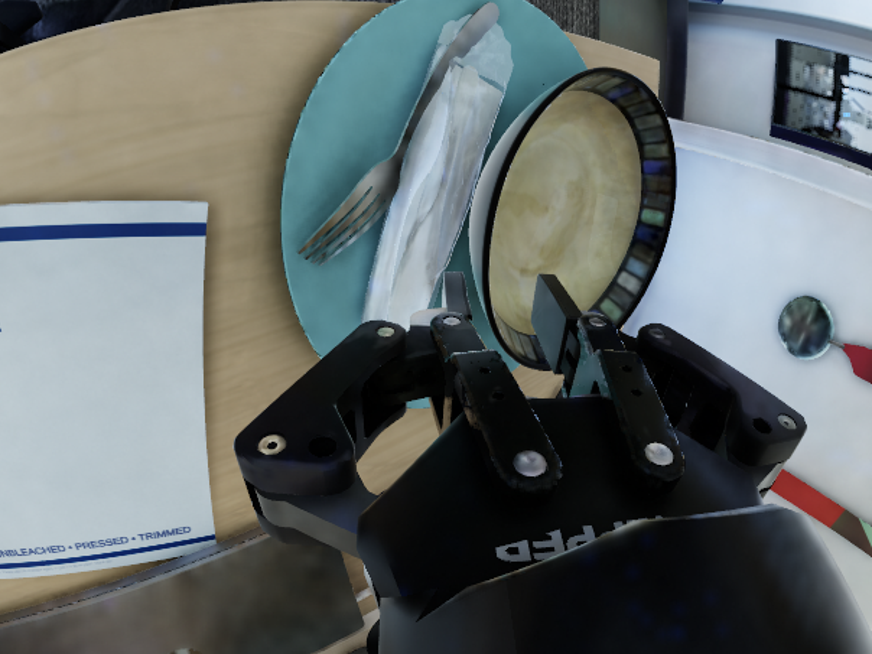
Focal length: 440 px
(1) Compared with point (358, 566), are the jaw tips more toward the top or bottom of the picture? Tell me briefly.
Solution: The jaw tips are nearer the top of the picture than point (358, 566).
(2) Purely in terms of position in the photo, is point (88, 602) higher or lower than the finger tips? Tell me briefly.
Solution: In the photo, point (88, 602) appears lower than the finger tips.
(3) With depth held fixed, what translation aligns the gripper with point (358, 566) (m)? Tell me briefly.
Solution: Jog 0.08 metres to the left and 0.32 metres down.
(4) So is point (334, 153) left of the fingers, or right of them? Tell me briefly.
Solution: From what I can see, left.
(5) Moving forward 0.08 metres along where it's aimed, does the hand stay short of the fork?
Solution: yes
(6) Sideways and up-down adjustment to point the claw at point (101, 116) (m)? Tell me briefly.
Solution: The move is 0.16 metres to the left and 0.08 metres up.
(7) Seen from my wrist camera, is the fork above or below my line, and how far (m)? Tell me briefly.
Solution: Offset is 0.12 metres up.
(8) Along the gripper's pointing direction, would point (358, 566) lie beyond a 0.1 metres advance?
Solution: no
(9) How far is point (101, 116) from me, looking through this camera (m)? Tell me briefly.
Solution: Around 0.14 metres.
